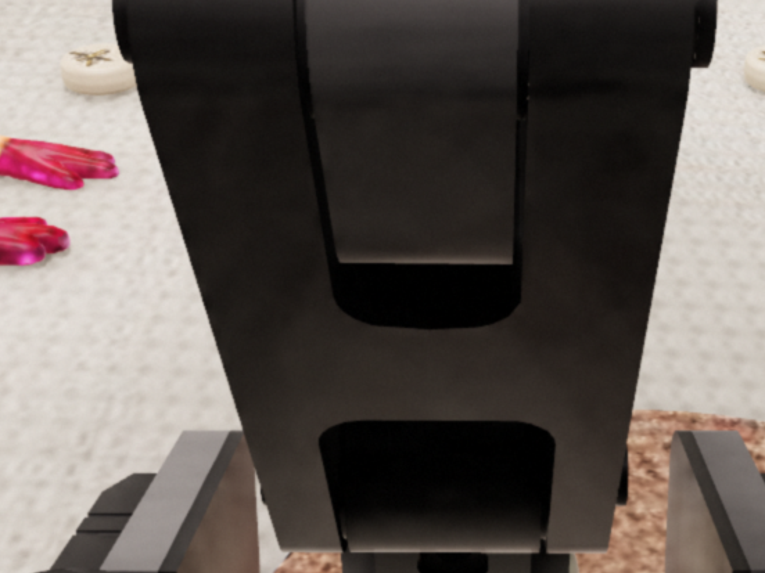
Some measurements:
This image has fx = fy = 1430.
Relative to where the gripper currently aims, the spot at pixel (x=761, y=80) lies 9.4 cm to the right and 0.6 cm up.
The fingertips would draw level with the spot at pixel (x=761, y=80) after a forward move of 33.4 cm.
